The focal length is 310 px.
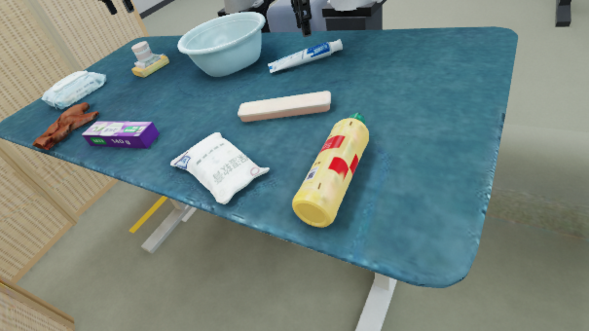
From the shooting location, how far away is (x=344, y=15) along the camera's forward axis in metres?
1.056

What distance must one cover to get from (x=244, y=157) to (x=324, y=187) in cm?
20.3

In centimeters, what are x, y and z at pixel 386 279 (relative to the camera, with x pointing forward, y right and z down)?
(106.5, 30.6, 38.1)

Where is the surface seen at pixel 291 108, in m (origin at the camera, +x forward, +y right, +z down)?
(0.674, -0.007, -0.121)

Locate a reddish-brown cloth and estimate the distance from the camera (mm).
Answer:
(65, 128), 832 mm

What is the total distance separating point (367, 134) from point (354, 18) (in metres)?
0.652

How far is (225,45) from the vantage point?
81.5 centimetres

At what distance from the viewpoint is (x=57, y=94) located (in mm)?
969

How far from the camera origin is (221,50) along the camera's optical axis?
0.832 meters

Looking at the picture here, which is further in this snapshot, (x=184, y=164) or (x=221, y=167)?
(x=184, y=164)

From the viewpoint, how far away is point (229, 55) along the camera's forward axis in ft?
2.789

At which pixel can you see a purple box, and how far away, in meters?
(122, 134), 0.706 meters

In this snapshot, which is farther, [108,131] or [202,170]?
[108,131]

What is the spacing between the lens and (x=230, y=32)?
1023 mm

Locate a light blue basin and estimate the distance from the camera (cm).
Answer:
(221,50), 83.2 cm

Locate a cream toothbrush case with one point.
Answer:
(263, 116)

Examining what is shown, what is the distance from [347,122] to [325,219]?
7.09 inches

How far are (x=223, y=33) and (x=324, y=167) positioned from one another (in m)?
0.757

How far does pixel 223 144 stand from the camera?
617mm

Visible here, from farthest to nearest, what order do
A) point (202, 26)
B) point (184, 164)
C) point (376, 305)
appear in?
1. point (376, 305)
2. point (202, 26)
3. point (184, 164)

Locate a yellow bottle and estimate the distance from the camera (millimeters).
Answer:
(346, 139), 507 millimeters

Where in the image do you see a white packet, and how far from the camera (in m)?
(218, 161), 0.582 m

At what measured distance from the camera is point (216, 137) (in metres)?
0.649
